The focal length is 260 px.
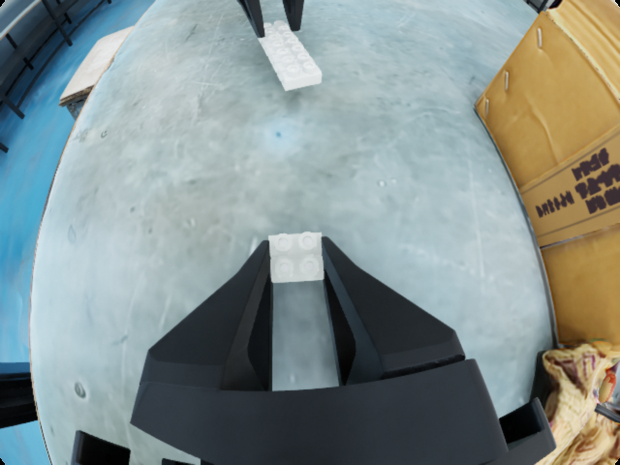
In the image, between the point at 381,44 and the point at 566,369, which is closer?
the point at 566,369

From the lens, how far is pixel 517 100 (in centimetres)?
13.5

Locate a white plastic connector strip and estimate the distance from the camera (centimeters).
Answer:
(303,66), 13.9 centimeters

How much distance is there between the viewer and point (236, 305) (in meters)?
0.063

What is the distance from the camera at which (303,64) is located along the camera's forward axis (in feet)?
0.457

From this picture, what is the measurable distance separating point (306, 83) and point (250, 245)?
0.345 feet

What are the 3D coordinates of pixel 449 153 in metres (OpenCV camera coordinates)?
(0.100, -0.057, 0.167)

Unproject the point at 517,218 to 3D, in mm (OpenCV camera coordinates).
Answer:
(154, -10, 153)

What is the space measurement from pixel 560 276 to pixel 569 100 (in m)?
0.120

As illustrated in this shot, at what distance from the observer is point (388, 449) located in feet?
0.104

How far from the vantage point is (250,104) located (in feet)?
0.570

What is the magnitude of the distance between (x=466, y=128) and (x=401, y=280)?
5.48 inches

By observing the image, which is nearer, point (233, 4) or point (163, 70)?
point (163, 70)

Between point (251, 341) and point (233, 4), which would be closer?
point (251, 341)

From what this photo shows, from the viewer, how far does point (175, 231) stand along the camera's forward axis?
143mm

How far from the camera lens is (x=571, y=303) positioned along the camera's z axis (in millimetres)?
115

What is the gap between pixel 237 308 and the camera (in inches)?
2.44

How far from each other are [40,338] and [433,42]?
46.1 centimetres
